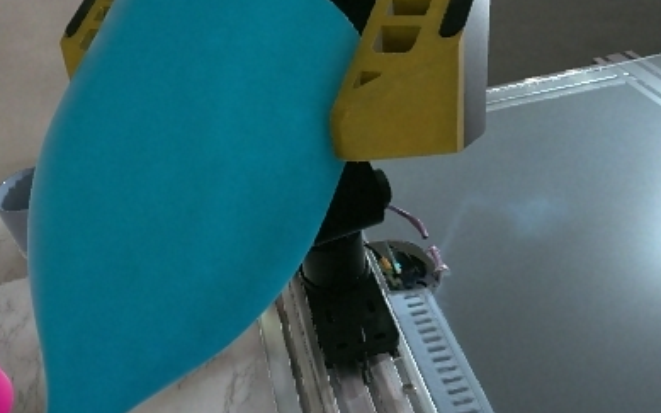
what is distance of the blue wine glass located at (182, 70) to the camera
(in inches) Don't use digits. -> five inches
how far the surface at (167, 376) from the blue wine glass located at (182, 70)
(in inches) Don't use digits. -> three inches
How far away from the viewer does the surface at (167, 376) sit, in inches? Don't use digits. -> five inches
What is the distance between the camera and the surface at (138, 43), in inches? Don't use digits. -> five inches
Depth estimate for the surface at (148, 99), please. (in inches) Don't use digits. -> five inches
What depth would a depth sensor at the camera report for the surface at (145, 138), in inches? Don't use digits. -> five inches
